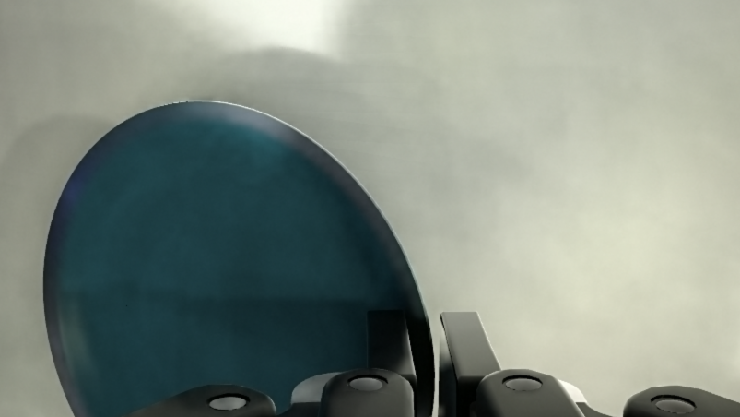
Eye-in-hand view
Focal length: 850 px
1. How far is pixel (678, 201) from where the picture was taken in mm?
208
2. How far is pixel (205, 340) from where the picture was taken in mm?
188
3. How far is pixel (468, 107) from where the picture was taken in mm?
215
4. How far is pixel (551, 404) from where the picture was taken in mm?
106
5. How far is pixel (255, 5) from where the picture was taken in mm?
223
